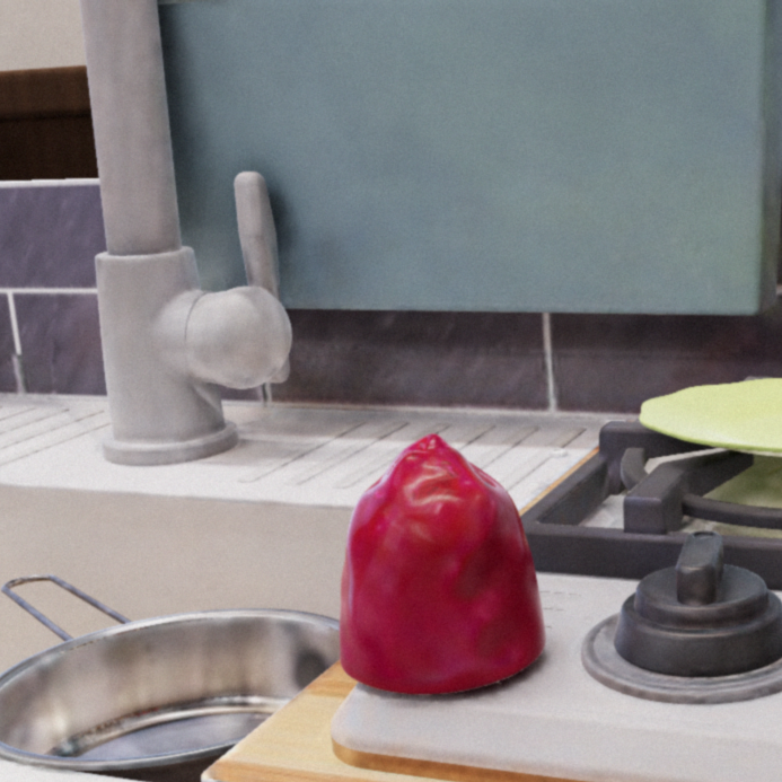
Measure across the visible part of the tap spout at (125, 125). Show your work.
Physical span ≈ 2.6 cm
Edges: (93, 129), (169, 122)
Span in pixels = sqrt((169 - 93)^2 + (129 - 122)^2) = 76 px
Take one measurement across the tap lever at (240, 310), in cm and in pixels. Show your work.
Physical span ≈ 7.7 cm
Edges: (235, 388), (250, 171)
Span in pixels = sqrt((250 - 235)^2 + (388 - 171)^2) = 218 px
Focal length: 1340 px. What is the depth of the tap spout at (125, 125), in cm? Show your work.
Depth = focal length * physical span / span in pixels = 1340 * 2.6 / 76 = 45.8 cm
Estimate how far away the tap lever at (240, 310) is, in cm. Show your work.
Depth = focal length * physical span / span in pixels = 1340 * 7.7 / 218 = 47.3 cm
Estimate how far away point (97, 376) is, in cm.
58.7
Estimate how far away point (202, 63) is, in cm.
47.8
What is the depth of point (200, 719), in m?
0.38
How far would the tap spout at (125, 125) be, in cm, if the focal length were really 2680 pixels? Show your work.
Depth = focal length * physical span / span in pixels = 2680 * 2.6 / 76 = 91.7 cm
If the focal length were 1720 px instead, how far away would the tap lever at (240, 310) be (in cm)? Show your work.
Depth = focal length * physical span / span in pixels = 1720 * 7.7 / 218 = 60.8 cm
